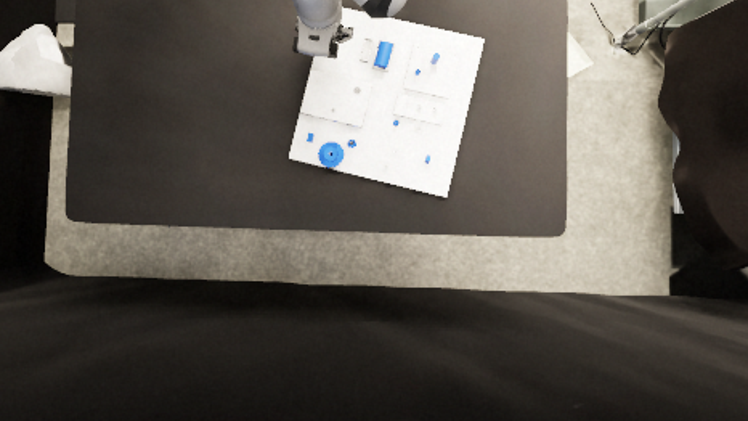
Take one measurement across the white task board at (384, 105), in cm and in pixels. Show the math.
Physical span ≈ 38.5 cm
Edge pixels: (367, 178), (405, 21)
Apparent span = √((405 − 367)² + (178 − 21)²) = 162 px
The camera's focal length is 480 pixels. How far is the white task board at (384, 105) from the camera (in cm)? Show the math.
Depth = focal length × physical span ÷ apparent span = 480 × 38.5 ÷ 162 = 114.1 cm
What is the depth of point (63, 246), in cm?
199.1
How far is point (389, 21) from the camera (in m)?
1.144
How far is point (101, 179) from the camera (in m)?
1.171
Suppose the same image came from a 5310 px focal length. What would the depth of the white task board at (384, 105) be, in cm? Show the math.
Depth = focal length × physical span ÷ apparent span = 5310 × 38.5 ÷ 162 = 1261.9 cm
